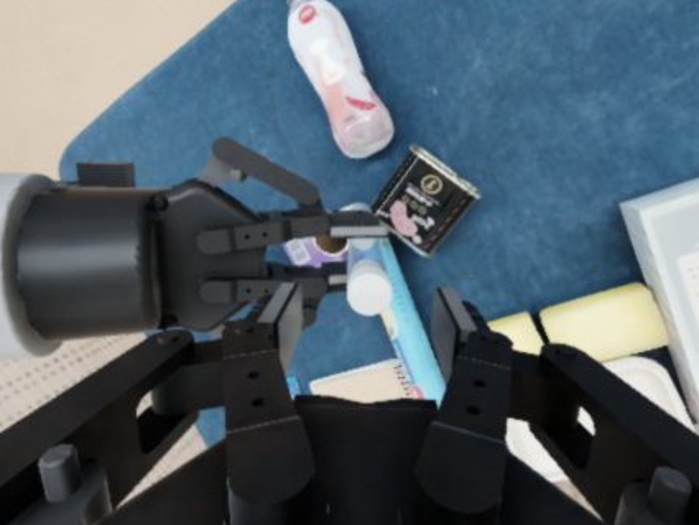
Between the point at (267, 483) and the clear cylinder at pixel (367, 255), the one that lies farther from the camera is the clear cylinder at pixel (367, 255).
Between the black tin can at pixel (423, 201) and the point at (321, 288), the greater distance from the camera belongs to the black tin can at pixel (423, 201).
The yellow sponge at pixel (611, 326) is at a depth of 415 mm.
In the real scene, the point at (561, 185) and the point at (571, 41) are separated by 147 mm, point to point.
Between the point at (681, 486) and the point at (561, 185), the lens is nearest to the point at (681, 486).
